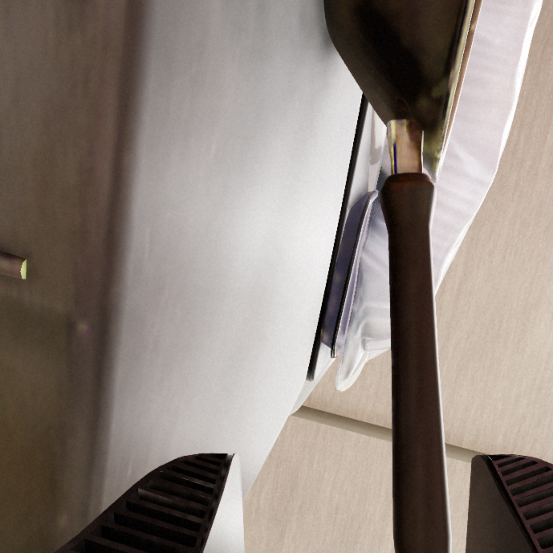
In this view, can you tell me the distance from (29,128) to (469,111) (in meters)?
0.426

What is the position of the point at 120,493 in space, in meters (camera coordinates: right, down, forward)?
(-0.046, 0.064, 0.207)

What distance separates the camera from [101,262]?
162 mm

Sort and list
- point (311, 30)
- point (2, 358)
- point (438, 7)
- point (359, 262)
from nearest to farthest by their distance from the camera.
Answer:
point (2, 358) < point (438, 7) < point (311, 30) < point (359, 262)

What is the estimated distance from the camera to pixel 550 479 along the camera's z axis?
0.394 ft

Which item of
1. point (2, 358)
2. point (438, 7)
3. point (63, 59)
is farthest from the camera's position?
point (438, 7)

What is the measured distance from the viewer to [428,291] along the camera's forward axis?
25.8cm

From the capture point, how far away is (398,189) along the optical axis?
26.5cm

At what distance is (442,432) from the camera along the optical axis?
0.247m

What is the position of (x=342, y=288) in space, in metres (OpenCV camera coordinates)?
(0.050, 0.009, 0.527)

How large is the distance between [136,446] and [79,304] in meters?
0.064

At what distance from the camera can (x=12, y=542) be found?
19.0 centimetres

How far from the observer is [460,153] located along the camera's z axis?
0.523 m

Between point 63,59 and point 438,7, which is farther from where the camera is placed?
point 438,7

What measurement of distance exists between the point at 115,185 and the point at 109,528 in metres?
0.077

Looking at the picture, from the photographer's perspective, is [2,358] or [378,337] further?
[378,337]

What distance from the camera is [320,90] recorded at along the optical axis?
33.3cm

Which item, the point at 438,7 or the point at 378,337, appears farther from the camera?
the point at 378,337

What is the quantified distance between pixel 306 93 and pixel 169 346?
14.4cm

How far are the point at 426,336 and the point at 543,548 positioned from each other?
150mm

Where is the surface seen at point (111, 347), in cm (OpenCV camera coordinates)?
(-4.0, 1.8, 17.4)

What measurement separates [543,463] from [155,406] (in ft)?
0.418

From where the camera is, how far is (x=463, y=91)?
520mm
